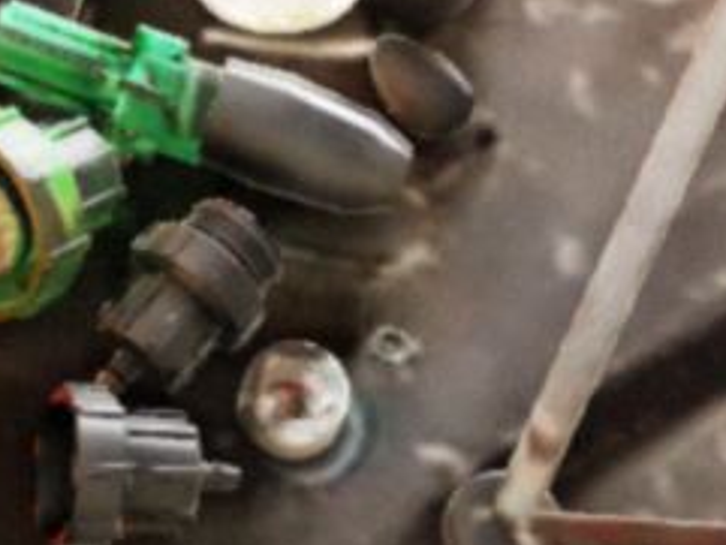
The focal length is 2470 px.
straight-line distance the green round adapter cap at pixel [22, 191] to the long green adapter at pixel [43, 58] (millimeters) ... 62
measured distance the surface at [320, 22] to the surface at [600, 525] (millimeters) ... 190
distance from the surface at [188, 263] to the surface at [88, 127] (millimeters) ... 58
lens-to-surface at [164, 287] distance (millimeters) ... 697
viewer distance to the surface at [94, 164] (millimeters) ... 711
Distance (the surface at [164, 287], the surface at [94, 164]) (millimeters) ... 44
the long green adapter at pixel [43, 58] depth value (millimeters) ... 724
